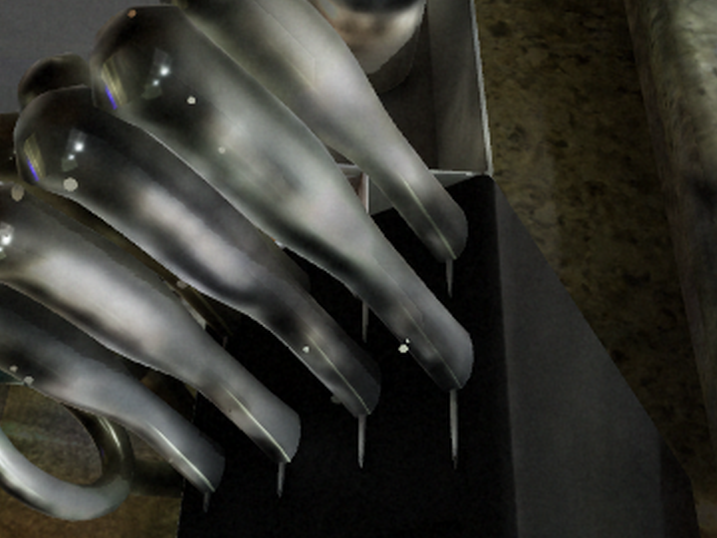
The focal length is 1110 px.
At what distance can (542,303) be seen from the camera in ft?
1.14

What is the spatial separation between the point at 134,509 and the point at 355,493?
8.90 inches

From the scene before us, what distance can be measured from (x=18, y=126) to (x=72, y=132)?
0.047 feet

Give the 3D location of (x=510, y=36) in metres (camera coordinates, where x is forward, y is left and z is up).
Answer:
(0.709, -0.097, 0.149)

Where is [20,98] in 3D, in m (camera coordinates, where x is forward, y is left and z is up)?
(0.274, 0.085, 0.043)

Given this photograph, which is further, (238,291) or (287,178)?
(238,291)

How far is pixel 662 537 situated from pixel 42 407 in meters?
0.28

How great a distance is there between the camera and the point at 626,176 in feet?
2.12

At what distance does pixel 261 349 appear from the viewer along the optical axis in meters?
0.35

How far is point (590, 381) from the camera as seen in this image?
0.38 metres

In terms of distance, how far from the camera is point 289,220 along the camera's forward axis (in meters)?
0.24

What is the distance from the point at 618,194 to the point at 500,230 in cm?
32.6

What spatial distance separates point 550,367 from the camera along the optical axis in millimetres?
336

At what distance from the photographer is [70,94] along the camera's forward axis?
0.23m

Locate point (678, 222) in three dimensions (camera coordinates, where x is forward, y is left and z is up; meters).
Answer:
(0.609, -0.173, 0.026)

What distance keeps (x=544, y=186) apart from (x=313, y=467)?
1.180 ft

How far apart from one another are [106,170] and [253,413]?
9.7cm

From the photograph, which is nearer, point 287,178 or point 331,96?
point 287,178

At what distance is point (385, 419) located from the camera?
1.003ft

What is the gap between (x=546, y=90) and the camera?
26.86 inches
